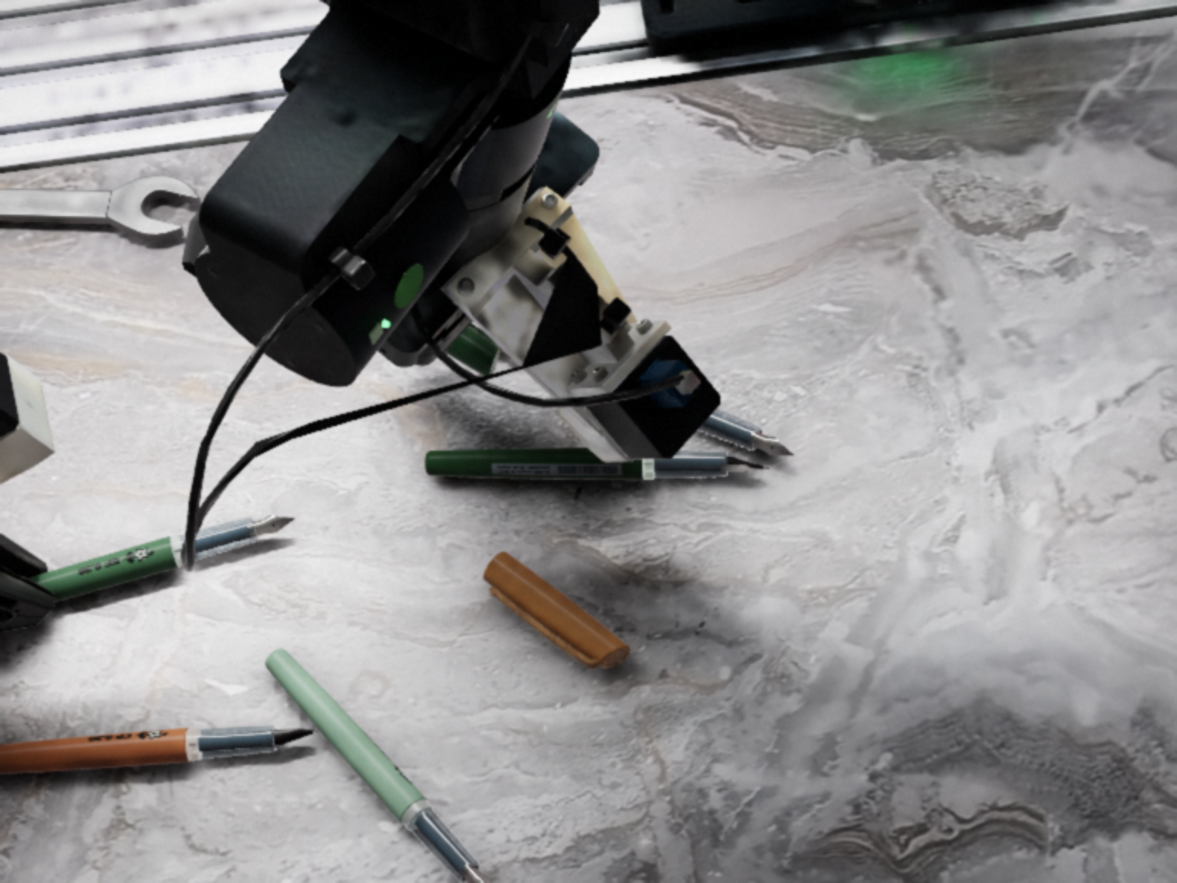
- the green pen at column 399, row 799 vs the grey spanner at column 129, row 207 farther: the grey spanner
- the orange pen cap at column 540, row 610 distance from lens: 92.9cm
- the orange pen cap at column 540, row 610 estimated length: 5.9cm
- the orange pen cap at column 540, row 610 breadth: 1.6cm
